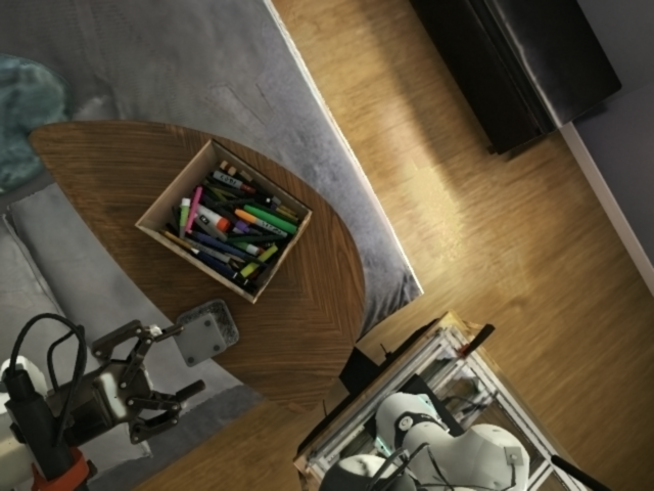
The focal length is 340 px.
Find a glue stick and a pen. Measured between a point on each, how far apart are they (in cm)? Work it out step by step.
Glue stick: pixel (211, 215), depth ≈ 65.2 cm
Pen: pixel (197, 234), depth ≈ 62.6 cm
Offset in the image plane ≈ 4.1 cm
Depth offset = 65.2 − 62.6 = 2.6 cm
Straight-line distance = √(offset in the image plane² + depth offset²) = √(4.1² + 2.6²) = 4.9 cm
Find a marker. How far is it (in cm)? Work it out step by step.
Position in the image: (249, 216)
Edges: (235, 210), (286, 236)
Span in pixels = √((286 − 235)² + (236 − 210)²) = 57 px
True span ≈ 10.6 cm
Distance from the camera = focal length × true span / span in pixels = 340 × 10.6 / 57 = 63.2 cm
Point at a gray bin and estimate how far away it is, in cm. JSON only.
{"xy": [207, 336], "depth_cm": 58.0}
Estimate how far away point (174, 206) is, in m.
0.656
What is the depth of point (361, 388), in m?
1.009
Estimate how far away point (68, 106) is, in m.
1.107
